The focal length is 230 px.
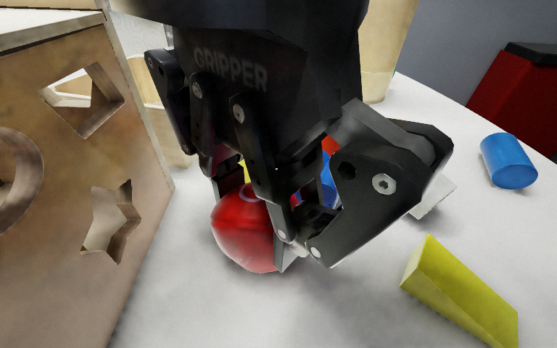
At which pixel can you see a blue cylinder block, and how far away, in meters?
(513, 175), 0.205 meters

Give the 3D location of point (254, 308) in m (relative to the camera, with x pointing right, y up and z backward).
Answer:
(-0.014, -0.079, -0.132)

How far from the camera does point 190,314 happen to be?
129 mm

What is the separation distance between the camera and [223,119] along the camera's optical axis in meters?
0.095

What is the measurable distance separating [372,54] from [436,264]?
10.78 inches

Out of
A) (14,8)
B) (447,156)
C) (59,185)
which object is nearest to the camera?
(447,156)

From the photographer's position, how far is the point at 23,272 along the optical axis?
77 mm

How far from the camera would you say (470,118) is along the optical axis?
32.5 centimetres

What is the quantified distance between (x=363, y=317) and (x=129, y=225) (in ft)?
0.503

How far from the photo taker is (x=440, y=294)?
12.6 cm

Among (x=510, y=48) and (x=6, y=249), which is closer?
(x=6, y=249)

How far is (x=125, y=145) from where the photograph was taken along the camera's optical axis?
131mm

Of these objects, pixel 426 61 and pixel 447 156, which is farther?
pixel 426 61

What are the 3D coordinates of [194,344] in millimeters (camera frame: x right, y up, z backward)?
(-44, -89, -119)

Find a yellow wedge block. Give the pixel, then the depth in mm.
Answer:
(494, 317), 126 mm

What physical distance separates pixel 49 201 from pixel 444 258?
19.9cm

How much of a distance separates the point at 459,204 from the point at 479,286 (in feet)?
0.279

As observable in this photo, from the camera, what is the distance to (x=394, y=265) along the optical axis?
15.5 cm

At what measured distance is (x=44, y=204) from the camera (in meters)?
0.084
